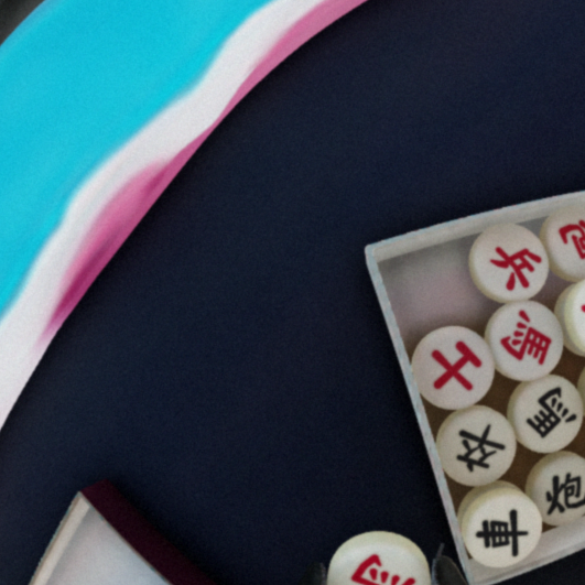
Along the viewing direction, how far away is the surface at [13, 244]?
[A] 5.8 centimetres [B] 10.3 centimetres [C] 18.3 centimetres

B

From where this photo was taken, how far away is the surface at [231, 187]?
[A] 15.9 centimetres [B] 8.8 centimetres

A

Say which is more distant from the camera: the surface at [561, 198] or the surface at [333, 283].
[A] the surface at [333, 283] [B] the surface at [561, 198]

A

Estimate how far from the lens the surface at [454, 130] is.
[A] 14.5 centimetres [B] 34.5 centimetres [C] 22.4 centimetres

A

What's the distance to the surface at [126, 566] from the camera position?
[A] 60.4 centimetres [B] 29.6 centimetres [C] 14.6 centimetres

C

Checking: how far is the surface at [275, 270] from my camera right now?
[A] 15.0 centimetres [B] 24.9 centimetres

A

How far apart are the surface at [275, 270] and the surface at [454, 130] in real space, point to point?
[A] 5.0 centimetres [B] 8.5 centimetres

B

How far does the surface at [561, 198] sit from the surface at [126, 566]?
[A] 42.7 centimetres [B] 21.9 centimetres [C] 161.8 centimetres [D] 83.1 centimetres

B

